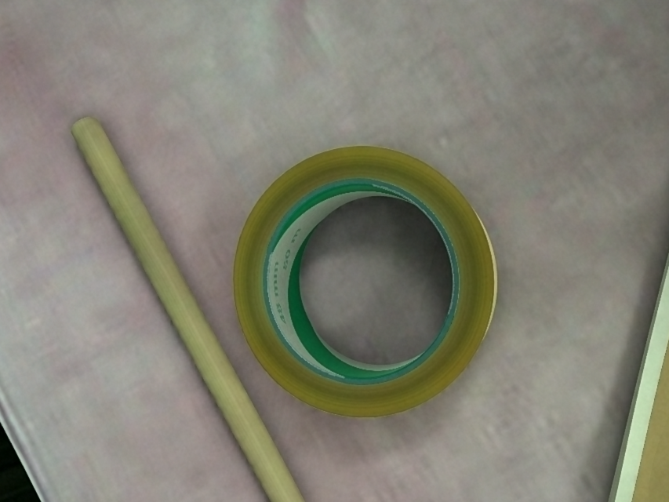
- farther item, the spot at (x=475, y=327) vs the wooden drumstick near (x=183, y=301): wooden drumstick near (x=183, y=301)
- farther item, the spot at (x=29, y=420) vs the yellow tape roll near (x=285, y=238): spot at (x=29, y=420)
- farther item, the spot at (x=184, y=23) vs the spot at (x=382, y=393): spot at (x=184, y=23)
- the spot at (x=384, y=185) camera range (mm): 331
